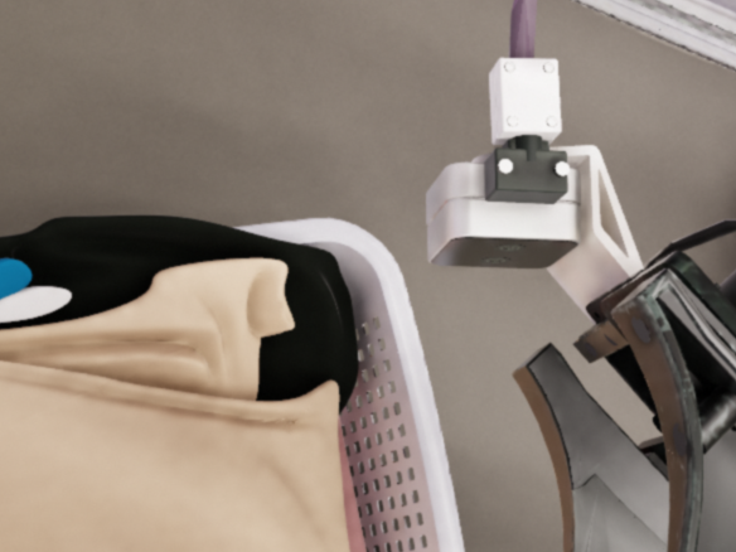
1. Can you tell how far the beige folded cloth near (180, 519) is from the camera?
roughly 65.3 cm
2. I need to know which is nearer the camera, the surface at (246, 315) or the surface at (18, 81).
the surface at (246, 315)
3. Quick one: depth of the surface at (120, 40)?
roughly 83.0 cm
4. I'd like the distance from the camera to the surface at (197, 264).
roughly 68.1 cm
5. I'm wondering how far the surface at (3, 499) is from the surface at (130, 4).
roughly 32.4 cm
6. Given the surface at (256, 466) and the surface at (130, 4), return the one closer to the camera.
the surface at (256, 466)
